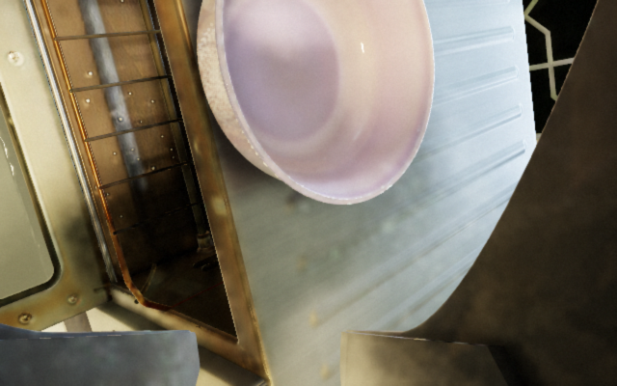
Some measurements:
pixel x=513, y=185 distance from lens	0.371 meters
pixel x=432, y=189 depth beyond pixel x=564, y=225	0.276 meters
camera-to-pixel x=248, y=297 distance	0.211 meters
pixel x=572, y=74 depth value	0.022 meters
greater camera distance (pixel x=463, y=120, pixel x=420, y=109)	pixel x=463, y=120
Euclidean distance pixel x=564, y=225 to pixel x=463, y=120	0.316 meters
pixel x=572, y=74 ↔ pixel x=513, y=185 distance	0.378 meters
